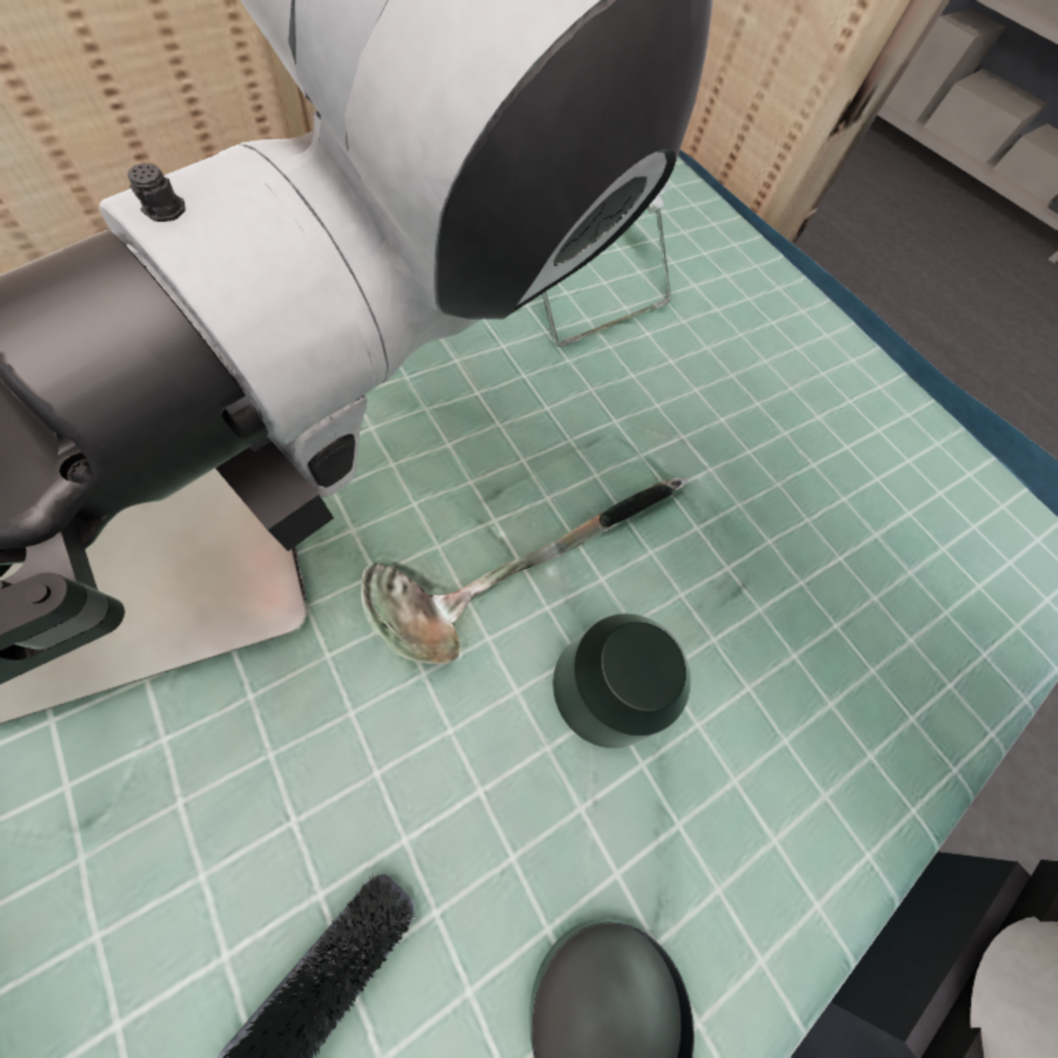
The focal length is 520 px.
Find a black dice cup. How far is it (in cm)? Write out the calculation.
Position in the image: (598, 674)
Edges: (593, 625), (649, 736)
Size in pixels = √((649 − 593)² + (736 − 625)²) = 124 px
True size ≈ 6.7 cm
Distance from the camera = focal length × true size / size in pixels = 520 × 6.7 / 124 = 28.1 cm
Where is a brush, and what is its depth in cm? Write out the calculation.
Position in the image: (323, 982)
Edges: (298, 961), (349, 1005)
Size in pixels = √((349 − 298)² + (1005 − 961)²) = 67 px
True size ≈ 3.2 cm
Distance from the camera = focal length × true size / size in pixels = 520 × 3.2 / 67 = 24.8 cm
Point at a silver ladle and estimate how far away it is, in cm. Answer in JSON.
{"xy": [391, 620], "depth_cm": 32.9}
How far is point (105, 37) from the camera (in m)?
0.43
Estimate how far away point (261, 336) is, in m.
0.15
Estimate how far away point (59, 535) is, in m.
0.15
